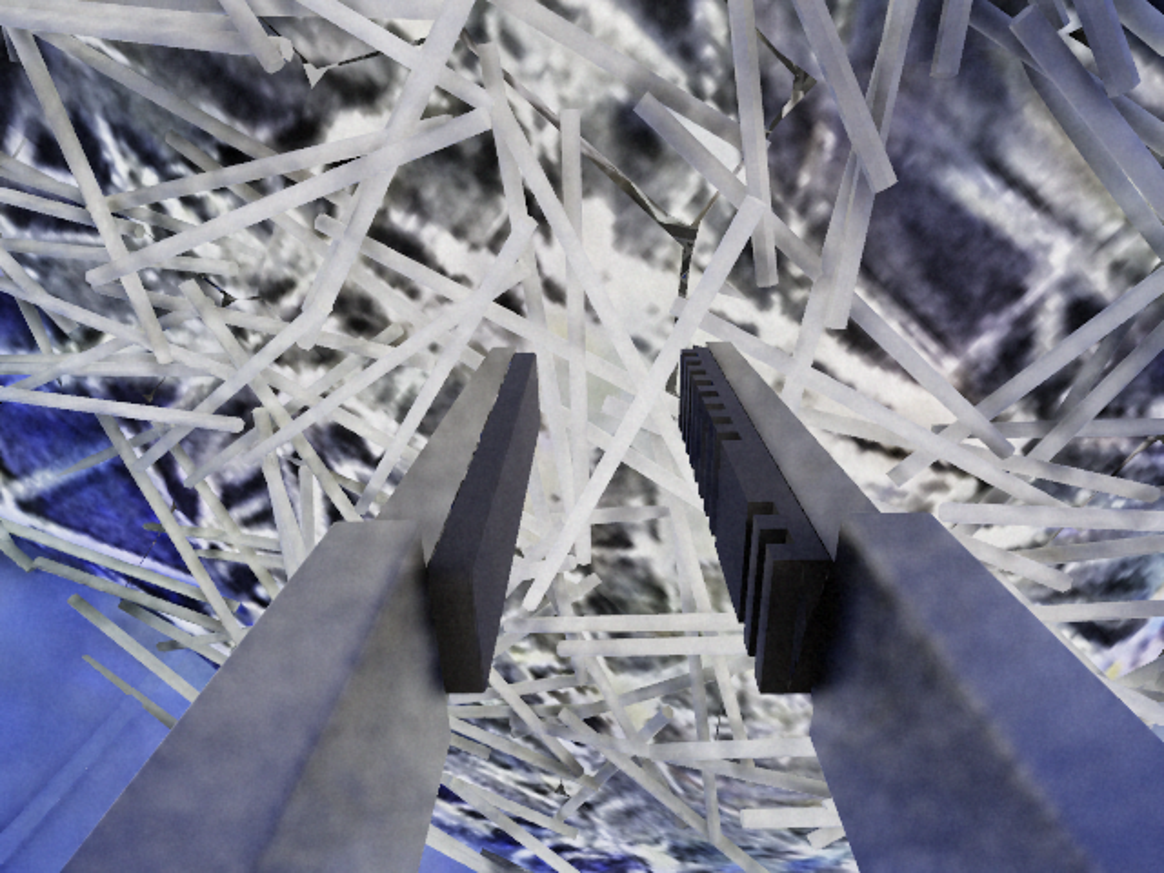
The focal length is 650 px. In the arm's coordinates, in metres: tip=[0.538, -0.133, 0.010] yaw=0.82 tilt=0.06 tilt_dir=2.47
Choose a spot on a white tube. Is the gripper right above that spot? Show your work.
White tube: pixel (575, 348)
Going straight down, the gripper lands at: (607, 326)
Gap right in the picture ~ -0.007 m
Gap up in the picture ~ -0.005 m
Picture right, in the arm's axes = (cos(yaw), sin(yaw)) = (cos(0.82), sin(0.82)) = (0.682, 0.731)
Picture up, in the arm's axes = (-sin(yaw), cos(yaw)) = (-0.731, 0.682)
Move = gap right * picture right + gap up * picture up = -0.007 * (0.682, 0.731) + (-0.005) * (-0.731, 0.682) = (-0.001, -0.009) m
Target = tip + move = (0.538, -0.133) + (-0.001, -0.009) = (0.537, -0.142) m
Distance to move = sqrt((-0.001)**2 + (-0.009)**2) = 0.009 m
Lined up (within 0.02 m)? 0.009 < 0.02, so yes
